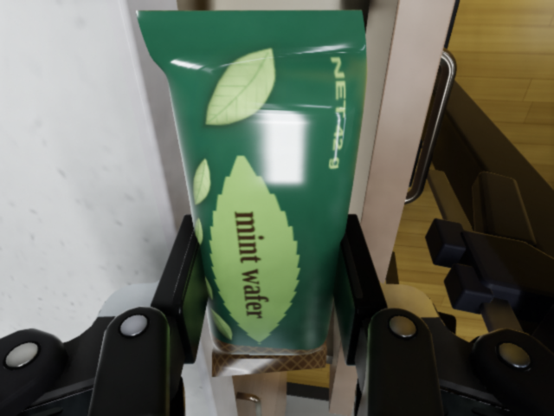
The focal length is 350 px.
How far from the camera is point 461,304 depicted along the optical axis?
18.9 cm

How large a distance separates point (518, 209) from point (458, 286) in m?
0.109

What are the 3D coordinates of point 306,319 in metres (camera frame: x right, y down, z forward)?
(0.009, 0.034, 0.108)

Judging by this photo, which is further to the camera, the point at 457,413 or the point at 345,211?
the point at 345,211

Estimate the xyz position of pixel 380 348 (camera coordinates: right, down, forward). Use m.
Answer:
(0.019, 0.026, 0.064)

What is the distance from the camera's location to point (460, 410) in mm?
66

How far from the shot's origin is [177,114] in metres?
0.077

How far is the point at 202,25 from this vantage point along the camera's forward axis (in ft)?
0.228

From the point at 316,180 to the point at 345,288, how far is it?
0.092 feet

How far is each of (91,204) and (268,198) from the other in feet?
0.303

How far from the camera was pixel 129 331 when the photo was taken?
6.7 centimetres

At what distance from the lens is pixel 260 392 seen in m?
0.726

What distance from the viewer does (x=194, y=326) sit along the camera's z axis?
87 mm

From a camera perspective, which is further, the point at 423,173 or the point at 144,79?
the point at 423,173

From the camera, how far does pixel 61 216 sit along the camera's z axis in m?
0.147

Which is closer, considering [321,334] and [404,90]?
[321,334]

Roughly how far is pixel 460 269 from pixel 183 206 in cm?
15.4
